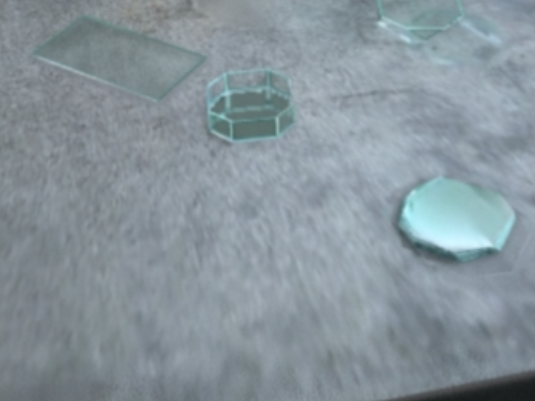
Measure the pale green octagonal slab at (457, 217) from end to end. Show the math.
Physical size ≈ 14.1 cm
Endpoints: (407, 203), (502, 230)
Size in pixels = sqrt((502 - 407)^2 + (230 - 203)^2) = 99 px
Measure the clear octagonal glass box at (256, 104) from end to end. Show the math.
Physical size ≈ 14.5 cm
Endpoints: (207, 109), (291, 101)
Size in pixels = sqrt((291 - 207)^2 + (109 - 101)^2) = 84 px
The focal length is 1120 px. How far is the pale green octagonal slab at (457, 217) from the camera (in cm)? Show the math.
Distance = focal length * physical size / size in pixels = 1120 * 14.1 / 99 = 159.5 cm
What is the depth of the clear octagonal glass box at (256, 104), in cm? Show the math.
Distance = focal length * physical size / size in pixels = 1120 * 14.5 / 84 = 193.3 cm
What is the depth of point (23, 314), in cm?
158.1
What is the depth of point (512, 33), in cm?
203.6
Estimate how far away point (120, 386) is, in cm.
146.3
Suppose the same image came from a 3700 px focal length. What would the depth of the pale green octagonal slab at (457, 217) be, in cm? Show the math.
Distance = focal length * physical size / size in pixels = 3700 * 14.1 / 99 = 527.0 cm
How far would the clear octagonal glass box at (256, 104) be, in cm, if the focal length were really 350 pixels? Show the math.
Distance = focal length * physical size / size in pixels = 350 * 14.5 / 84 = 60.4 cm
